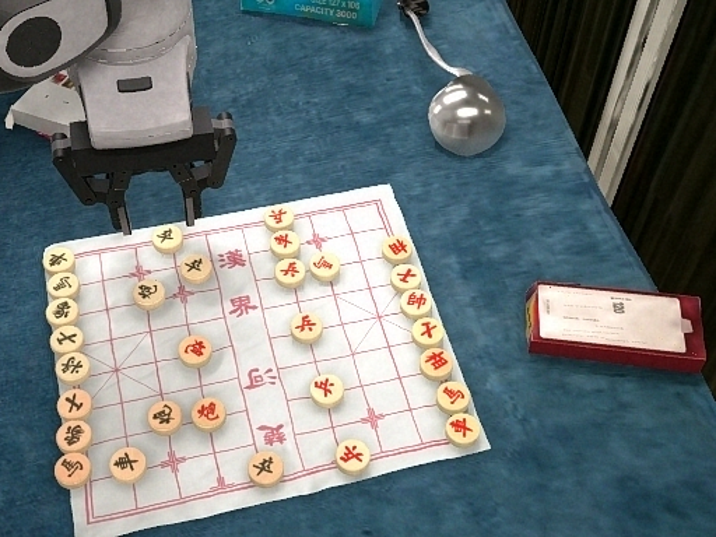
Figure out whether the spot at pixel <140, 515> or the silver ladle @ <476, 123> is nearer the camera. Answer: spot at pixel <140, 515>
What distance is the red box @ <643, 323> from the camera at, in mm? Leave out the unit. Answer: 797
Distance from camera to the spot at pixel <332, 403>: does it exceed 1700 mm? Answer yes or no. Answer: no
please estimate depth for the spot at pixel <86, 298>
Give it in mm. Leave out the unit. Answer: 813
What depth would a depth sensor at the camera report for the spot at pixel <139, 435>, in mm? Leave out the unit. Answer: 742
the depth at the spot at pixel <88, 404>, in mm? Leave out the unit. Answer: 744
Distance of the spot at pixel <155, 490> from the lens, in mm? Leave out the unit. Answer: 716
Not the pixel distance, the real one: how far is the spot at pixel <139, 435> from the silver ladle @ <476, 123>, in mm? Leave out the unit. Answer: 402
